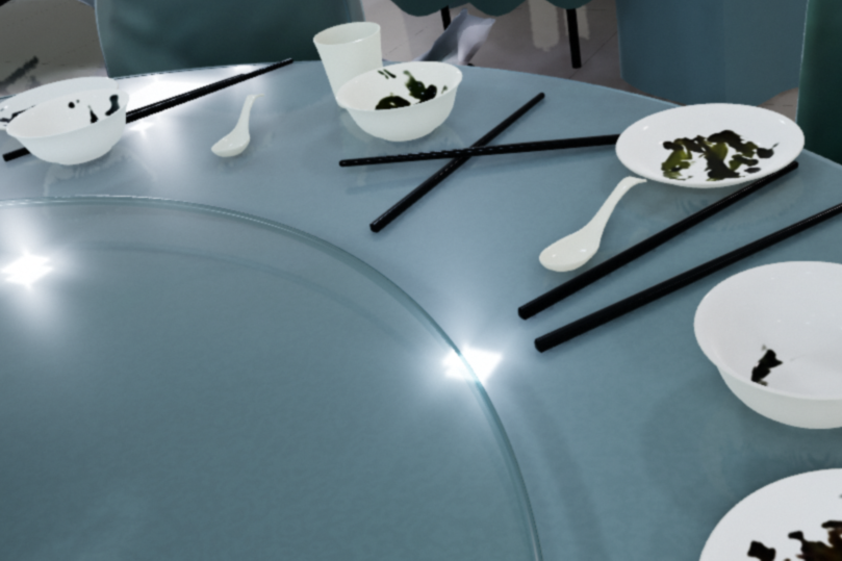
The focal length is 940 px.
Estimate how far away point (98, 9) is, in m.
1.381
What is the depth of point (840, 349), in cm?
51.3
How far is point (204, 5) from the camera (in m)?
1.311
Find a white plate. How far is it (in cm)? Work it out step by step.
Position in the image: (695, 138)
Opposite edges: (616, 151), (804, 140)
Apparent span = sqrt((804 - 616)^2 + (151 - 140)^2) = 188 px
True span ≈ 14.2 cm
Distance from the camera = focal length * true span / apparent span = 940 * 14.2 / 188 = 71.0 cm
